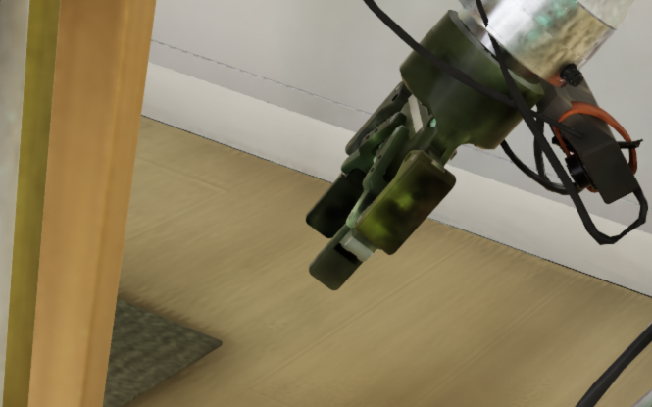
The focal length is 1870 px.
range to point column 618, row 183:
3 ft.
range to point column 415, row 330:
9 ft.
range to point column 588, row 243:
10 ft.
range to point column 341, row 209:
4 ft.
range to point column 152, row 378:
8 ft.
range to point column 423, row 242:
10 ft.
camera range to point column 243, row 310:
9 ft.
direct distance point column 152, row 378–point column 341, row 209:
4 ft.
